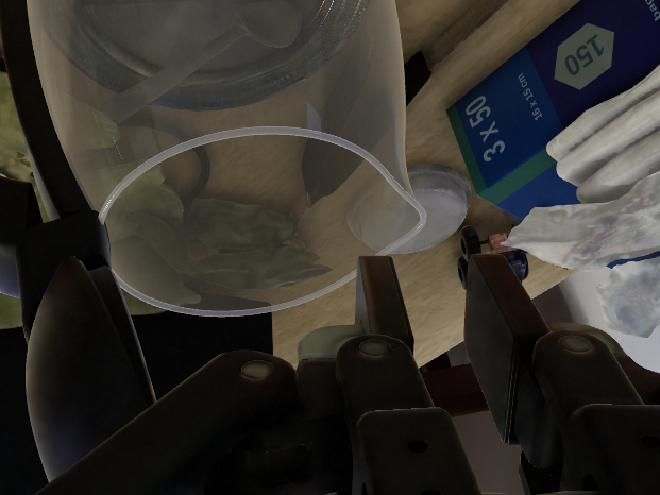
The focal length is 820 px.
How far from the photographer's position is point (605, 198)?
1.413ft

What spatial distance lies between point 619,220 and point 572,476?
35.2cm

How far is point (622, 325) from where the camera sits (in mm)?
533

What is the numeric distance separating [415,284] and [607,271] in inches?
27.54

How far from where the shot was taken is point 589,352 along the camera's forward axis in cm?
12.5

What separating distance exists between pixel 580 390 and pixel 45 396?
14.5 cm

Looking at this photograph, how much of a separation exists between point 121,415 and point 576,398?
11.5 cm

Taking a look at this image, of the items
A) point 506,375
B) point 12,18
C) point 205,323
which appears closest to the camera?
point 506,375

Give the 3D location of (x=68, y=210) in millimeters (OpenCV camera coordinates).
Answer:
(-87, -12, 272)

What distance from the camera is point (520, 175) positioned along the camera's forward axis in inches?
18.83

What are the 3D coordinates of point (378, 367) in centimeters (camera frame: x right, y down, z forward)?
(0.7, 1.8, 12.0)

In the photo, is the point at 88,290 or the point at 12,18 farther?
the point at 12,18

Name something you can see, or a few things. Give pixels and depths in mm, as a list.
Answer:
- white crumpled cloth [655, 189]: 412 mm

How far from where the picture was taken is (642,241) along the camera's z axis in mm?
449

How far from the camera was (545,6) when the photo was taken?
0.47m

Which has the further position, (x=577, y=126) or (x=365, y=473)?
(x=577, y=126)

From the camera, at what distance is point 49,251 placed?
10.04 inches

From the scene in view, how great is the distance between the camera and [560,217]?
0.43 m
